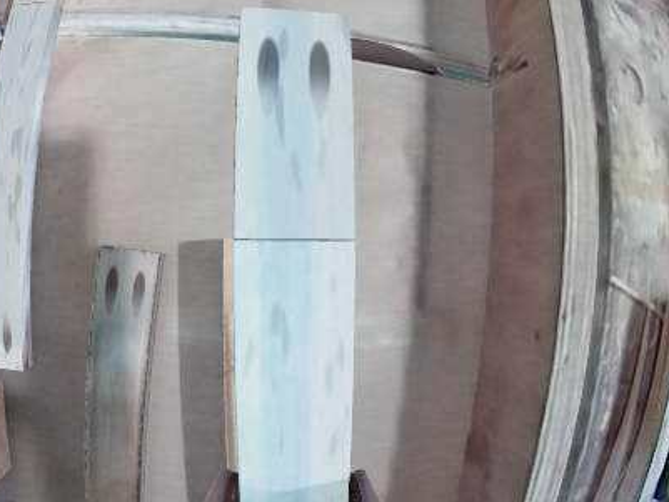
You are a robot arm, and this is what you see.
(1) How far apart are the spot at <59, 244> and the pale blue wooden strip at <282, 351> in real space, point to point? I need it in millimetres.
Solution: 242 mm
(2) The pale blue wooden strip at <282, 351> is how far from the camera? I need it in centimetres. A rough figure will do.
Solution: 15 cm
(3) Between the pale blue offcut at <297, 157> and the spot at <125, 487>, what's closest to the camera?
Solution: The pale blue offcut at <297, 157>
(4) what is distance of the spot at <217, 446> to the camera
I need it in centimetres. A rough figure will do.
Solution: 32 cm
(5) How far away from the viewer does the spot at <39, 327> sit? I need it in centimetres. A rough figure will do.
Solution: 29 cm
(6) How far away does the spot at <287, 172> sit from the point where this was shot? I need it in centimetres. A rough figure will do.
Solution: 15 cm
